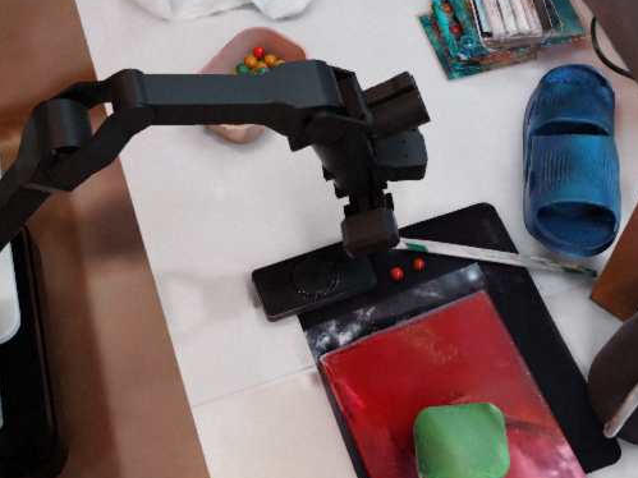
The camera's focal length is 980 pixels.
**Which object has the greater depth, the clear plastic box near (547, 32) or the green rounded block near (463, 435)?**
The clear plastic box.

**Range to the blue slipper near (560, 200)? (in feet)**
4ft.

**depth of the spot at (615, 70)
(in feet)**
4ft.

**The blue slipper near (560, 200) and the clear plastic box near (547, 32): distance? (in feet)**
1ft.

